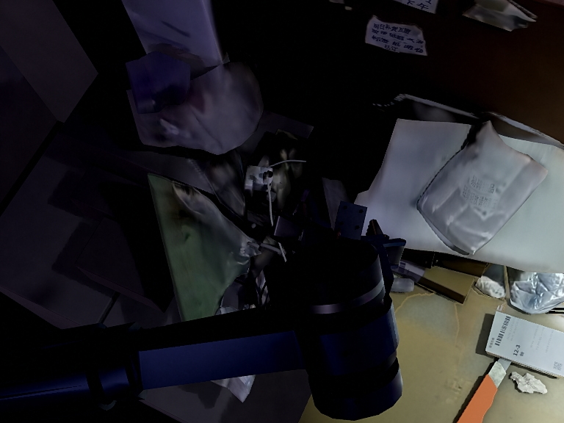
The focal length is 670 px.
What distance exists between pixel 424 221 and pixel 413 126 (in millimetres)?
176

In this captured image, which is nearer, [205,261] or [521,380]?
[521,380]

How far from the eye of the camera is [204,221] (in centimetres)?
129.8

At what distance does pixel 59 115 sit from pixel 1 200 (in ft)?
1.121

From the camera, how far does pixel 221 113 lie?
125.6 centimetres

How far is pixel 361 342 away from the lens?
413 millimetres

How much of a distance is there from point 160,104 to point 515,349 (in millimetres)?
757

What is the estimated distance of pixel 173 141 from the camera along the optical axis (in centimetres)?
130.4

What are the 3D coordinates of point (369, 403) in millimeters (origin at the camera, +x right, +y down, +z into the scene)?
(56, 123, 430)

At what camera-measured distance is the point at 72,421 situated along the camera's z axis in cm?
188.9

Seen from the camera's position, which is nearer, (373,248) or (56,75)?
(373,248)

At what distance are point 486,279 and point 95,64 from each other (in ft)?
3.543

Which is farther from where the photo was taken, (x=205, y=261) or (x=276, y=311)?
(x=205, y=261)

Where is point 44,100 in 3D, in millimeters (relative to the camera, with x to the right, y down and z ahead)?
(-787, -366, 2228)

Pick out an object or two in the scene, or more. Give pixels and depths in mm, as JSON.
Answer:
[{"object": "white packet", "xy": [473, 194], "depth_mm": 1050}, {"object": "green bag", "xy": [205, 266], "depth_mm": 1279}, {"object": "dark purple-blue box", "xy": [156, 73], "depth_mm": 1266}, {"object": "large bag", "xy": [219, 114], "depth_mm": 1256}]

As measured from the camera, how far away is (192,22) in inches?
47.59

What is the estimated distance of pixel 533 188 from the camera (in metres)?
1.052

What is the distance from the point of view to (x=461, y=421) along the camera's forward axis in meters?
1.041
